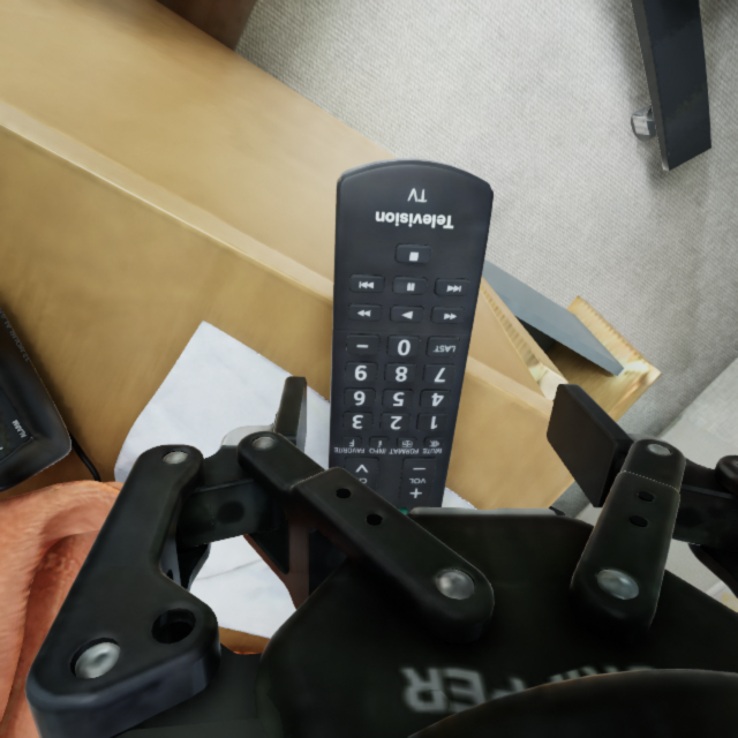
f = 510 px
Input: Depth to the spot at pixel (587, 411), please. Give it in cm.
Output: 15 centimetres from the camera.
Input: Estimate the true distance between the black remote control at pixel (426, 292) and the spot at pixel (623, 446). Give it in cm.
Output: They're about 7 centimetres apart.
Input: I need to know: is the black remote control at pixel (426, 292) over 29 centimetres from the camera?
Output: No.
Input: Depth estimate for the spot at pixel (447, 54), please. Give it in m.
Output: Roughly 0.82 metres from the viewpoint.
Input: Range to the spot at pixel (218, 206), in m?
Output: That's 0.21 metres.
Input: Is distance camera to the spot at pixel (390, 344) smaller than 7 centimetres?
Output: No.
